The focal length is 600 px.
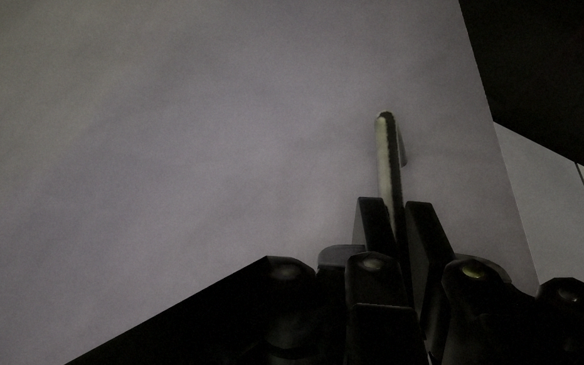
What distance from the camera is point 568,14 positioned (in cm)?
90.1

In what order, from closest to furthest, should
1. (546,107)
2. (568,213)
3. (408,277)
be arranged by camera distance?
(408,277)
(568,213)
(546,107)

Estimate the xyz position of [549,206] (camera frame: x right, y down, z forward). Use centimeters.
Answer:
(35.9, 3.3, 83.6)

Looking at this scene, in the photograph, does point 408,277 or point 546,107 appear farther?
point 546,107

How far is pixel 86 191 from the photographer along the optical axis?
27.1 cm

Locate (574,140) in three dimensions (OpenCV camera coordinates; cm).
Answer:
(50.5, -7.6, 106.9)

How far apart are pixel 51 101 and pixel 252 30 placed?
0.123 metres

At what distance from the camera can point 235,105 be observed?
0.932 feet

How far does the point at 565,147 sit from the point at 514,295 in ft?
3.462

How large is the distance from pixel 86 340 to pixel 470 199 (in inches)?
5.52

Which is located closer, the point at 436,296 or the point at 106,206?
the point at 436,296

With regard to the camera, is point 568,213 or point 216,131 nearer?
point 216,131

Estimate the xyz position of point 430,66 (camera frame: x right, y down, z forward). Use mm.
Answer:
(60, -50, 260)

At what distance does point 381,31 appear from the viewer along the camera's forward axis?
0.291 metres

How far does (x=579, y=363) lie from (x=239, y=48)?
239 millimetres

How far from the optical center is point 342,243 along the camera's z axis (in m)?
0.205

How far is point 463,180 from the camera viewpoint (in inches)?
8.19

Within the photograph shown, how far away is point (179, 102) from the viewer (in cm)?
30.1

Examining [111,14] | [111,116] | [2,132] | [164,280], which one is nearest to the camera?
[164,280]

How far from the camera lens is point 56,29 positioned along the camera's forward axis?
420 mm

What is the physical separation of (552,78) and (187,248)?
0.910 meters

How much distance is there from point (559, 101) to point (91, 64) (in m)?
0.870

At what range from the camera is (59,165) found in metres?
0.294
